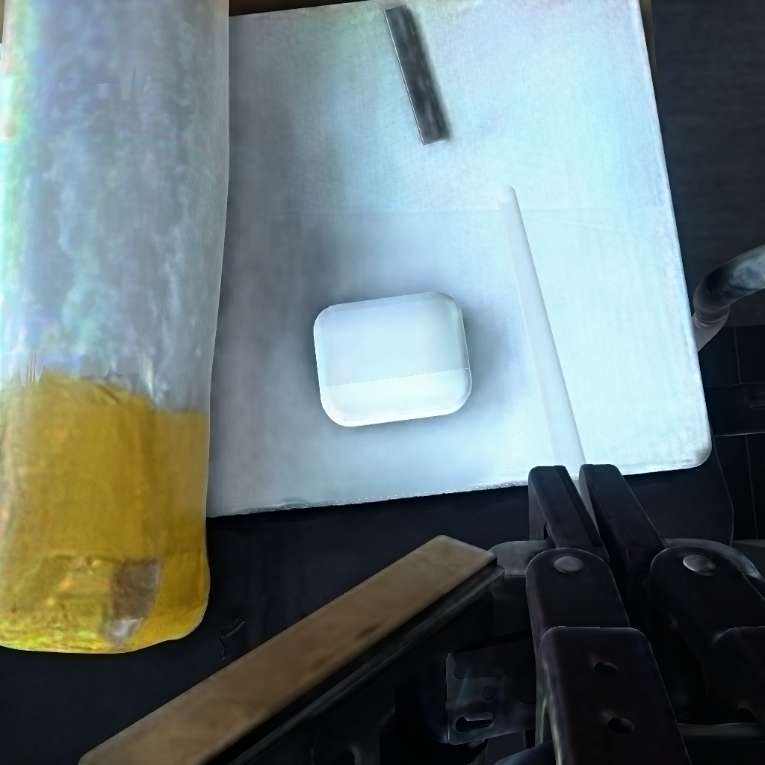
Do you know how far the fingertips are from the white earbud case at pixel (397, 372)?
137 mm
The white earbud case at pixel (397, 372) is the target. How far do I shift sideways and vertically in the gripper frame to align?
left 34 mm, down 10 mm
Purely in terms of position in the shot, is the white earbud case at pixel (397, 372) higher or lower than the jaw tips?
higher
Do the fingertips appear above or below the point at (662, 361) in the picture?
below
